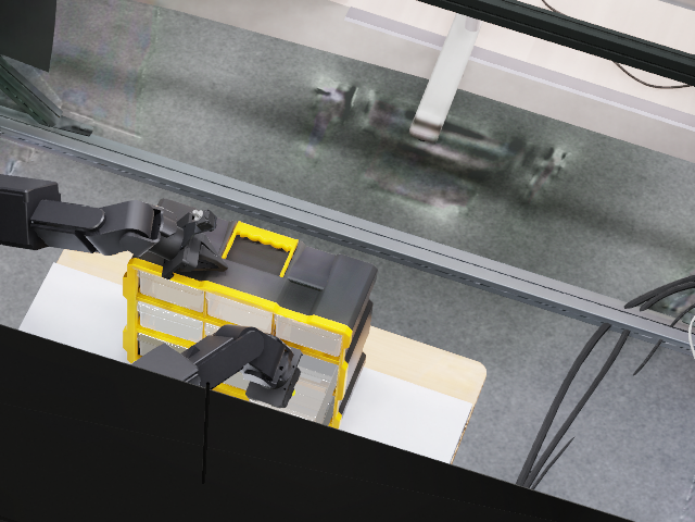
> please estimate depth for pixel <592, 240>
576 cm
> please estimate depth for pixel <690, 197>
584 cm
> please estimate depth for pixel <622, 297>
567 cm
> please estimate depth for pixel <377, 73>
599 cm
> please estimate depth for pixel <639, 294>
568 cm
